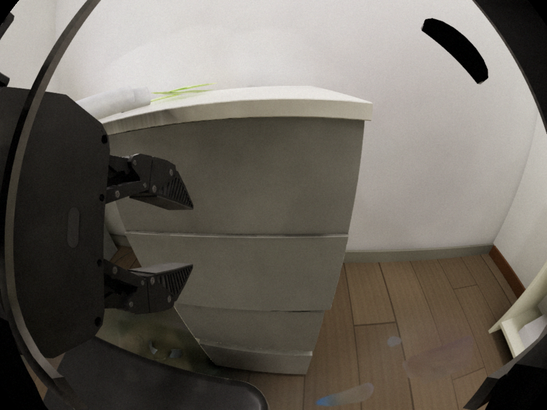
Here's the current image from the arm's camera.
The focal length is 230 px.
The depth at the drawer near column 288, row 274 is 308 mm.
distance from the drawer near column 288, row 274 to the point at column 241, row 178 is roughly 154 mm
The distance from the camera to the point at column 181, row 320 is 802 mm.
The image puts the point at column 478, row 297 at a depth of 731 mm.
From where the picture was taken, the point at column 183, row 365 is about 630 mm away.
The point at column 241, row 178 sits 240 mm from the camera.
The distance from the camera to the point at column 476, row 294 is 750 mm.
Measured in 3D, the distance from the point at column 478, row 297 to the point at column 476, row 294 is 23 mm.
